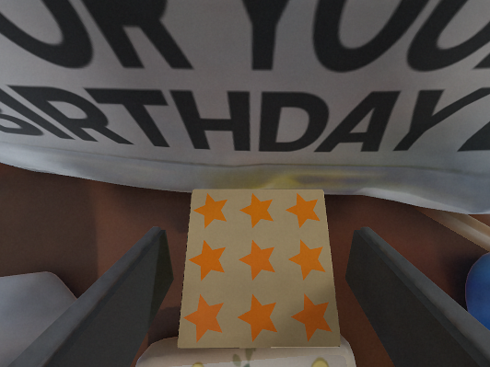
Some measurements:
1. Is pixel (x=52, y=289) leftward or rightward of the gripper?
Left, judging by the image.
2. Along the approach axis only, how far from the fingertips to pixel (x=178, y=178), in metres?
Approximately 0.017 metres.
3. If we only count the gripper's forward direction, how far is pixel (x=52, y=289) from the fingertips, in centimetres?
0.5 centimetres ahead.
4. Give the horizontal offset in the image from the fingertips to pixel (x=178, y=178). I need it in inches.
Something like 1.6 inches left.
